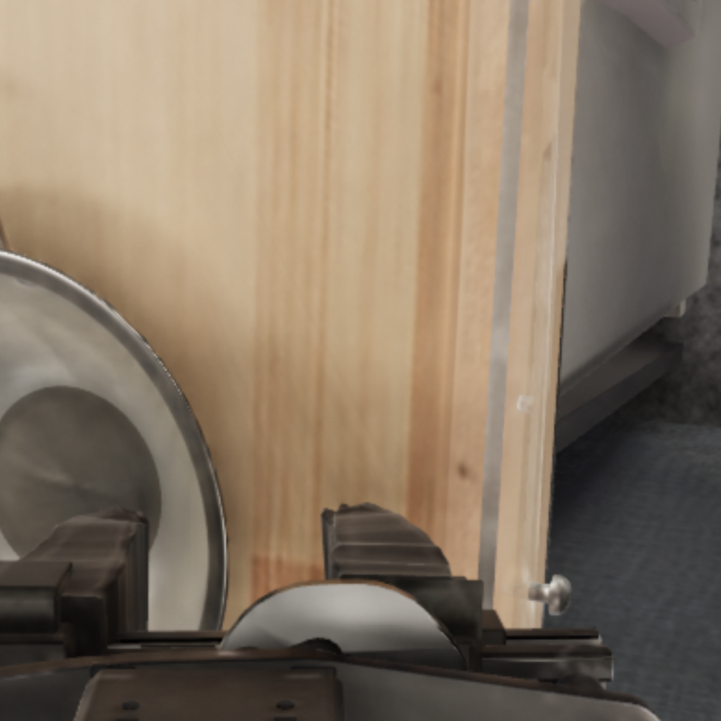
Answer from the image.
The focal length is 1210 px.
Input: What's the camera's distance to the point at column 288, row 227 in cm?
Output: 21.5 cm
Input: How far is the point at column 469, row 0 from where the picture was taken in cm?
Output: 19.9 cm
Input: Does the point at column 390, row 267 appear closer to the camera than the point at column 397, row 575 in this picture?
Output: no
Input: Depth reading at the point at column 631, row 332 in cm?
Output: 47.0 cm
